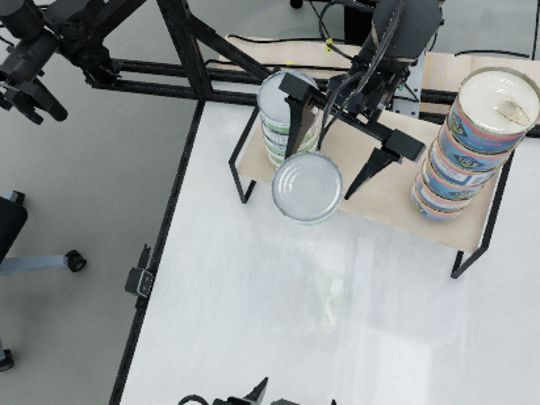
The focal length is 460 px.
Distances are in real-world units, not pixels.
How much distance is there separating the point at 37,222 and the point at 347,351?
1505 millimetres

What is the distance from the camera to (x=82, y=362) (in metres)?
1.605

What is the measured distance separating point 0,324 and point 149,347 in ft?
3.887

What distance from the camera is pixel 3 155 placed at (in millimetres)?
1970

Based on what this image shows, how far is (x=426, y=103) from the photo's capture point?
961mm

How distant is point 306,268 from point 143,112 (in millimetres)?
1391

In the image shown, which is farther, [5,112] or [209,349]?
[5,112]

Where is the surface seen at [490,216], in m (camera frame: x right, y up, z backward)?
(0.316, -0.020, -0.675)

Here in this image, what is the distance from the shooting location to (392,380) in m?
0.767

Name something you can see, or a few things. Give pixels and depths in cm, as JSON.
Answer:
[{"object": "gold topped can", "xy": [501, 92], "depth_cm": 50.5}, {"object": "tuna can", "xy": [317, 195], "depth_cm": 54.6}]

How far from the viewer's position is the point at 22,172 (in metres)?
1.927

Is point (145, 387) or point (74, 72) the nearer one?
point (145, 387)

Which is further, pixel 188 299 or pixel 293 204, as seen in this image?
pixel 188 299

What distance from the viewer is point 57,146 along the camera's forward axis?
196.2cm

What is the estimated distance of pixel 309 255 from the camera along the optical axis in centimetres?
86.1

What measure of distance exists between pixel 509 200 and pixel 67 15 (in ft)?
2.913

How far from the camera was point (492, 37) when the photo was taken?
1972 millimetres

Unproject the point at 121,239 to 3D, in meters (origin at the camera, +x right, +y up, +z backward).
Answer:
(-0.578, -0.146, -1.770)
